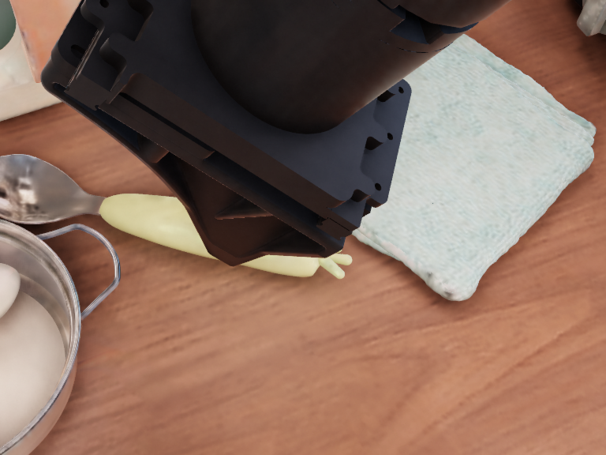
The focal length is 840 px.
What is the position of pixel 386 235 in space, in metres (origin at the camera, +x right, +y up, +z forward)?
(0.033, -0.003, 0.332)

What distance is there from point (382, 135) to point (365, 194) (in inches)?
0.89

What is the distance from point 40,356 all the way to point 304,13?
17.6cm

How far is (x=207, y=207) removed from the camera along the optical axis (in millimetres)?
291

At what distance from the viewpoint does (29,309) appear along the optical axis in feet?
1.04

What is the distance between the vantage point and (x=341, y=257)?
1.056ft

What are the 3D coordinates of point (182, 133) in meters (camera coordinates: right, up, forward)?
(-0.033, 0.025, 0.229)

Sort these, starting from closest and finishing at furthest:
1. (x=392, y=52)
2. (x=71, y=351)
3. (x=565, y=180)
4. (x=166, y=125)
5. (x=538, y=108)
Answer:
(x=392, y=52), (x=166, y=125), (x=71, y=351), (x=565, y=180), (x=538, y=108)

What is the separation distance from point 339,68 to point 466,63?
198 millimetres

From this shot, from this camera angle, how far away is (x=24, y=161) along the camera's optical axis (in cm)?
34.8

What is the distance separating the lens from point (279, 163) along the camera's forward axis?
22.3 cm

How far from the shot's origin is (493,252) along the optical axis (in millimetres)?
331

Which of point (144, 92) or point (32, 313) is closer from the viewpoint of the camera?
point (144, 92)

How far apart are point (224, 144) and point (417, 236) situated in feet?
0.43

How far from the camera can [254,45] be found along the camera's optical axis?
206 millimetres

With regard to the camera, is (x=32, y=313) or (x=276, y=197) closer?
(x=276, y=197)

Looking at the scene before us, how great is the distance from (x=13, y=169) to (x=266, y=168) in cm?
16.2

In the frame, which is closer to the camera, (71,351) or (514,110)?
(71,351)

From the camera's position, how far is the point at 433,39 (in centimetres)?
19.5

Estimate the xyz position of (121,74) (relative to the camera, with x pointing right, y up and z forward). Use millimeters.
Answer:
(-44, 37, 205)

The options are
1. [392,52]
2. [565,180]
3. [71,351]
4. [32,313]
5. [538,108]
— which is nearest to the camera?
[392,52]

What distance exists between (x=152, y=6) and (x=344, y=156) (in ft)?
0.21

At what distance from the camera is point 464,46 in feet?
1.31
